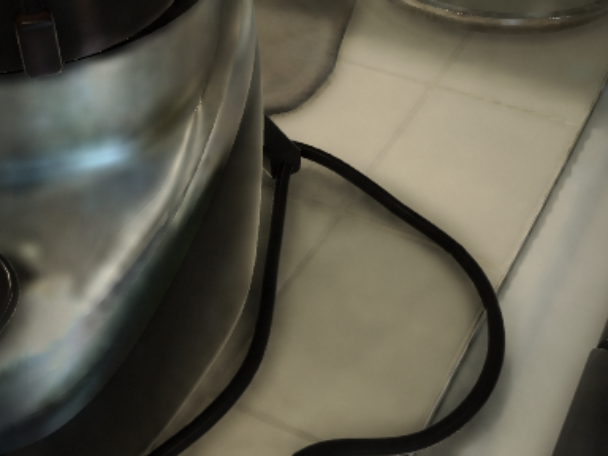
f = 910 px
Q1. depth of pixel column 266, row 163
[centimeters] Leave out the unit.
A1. 41.1

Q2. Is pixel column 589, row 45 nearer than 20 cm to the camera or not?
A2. no

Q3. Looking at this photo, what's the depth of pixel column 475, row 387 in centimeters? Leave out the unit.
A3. 33.4

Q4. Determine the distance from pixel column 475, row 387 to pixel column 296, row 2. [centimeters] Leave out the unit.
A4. 27.9

